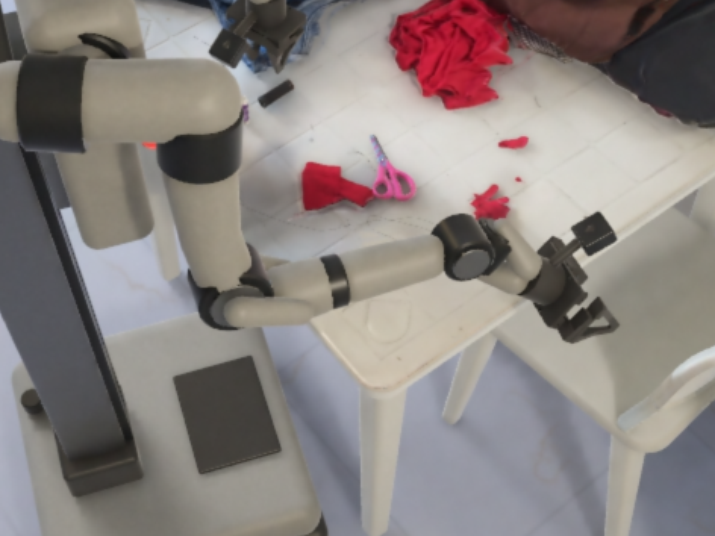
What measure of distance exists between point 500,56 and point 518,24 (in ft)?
0.249

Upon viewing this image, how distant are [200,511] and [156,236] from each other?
23.25 inches

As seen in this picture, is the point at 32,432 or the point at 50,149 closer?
the point at 50,149

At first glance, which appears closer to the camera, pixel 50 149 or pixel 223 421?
pixel 50 149

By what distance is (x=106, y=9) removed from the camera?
3.992 ft

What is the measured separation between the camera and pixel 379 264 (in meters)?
1.438

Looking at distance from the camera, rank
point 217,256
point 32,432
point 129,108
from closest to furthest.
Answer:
point 129,108
point 217,256
point 32,432

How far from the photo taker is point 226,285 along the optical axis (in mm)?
1356

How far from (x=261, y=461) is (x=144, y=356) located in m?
0.303

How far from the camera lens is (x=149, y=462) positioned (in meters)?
2.148

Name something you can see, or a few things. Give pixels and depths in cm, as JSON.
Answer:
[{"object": "pink scissors", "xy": [382, 159], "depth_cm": 184.6}, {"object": "crumpled red shirt", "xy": [452, 58], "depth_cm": 191.6}, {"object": "brown folded trousers", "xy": [609, 8], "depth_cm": 189.6}]

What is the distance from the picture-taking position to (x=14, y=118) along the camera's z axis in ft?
3.871

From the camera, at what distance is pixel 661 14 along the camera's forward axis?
1.932m

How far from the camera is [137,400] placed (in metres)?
2.213

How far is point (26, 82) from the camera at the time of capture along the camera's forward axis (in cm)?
116.8

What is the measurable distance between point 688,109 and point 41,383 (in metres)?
1.042

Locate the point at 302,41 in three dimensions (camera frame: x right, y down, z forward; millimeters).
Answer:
(-86, -352, 1932)

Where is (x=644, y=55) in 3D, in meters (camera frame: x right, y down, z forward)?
(0.430, -0.319, 1.888)
